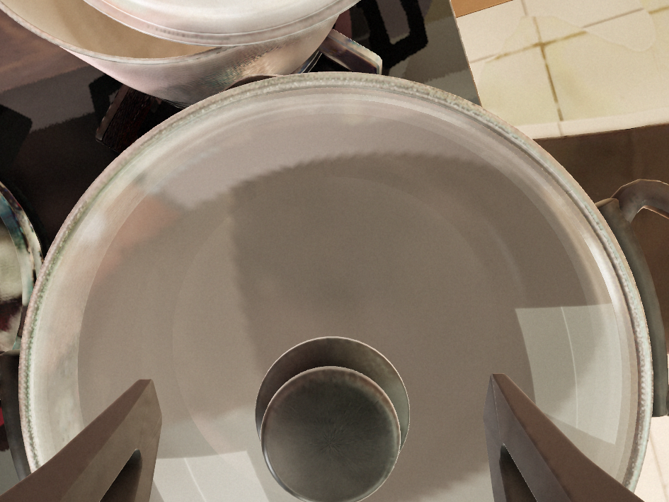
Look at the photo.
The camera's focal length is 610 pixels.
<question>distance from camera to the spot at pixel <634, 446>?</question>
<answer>roughly 8.6 inches</answer>
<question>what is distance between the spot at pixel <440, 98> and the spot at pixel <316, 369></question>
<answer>roughly 4.1 inches</answer>
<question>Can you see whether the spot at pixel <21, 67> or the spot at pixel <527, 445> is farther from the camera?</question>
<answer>the spot at pixel <21, 67></answer>
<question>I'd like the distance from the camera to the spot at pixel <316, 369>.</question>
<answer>roughly 6.9 inches</answer>
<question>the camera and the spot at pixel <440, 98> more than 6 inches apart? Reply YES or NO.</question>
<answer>YES</answer>
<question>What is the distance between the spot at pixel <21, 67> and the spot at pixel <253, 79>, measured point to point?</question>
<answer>roughly 9.1 inches</answer>
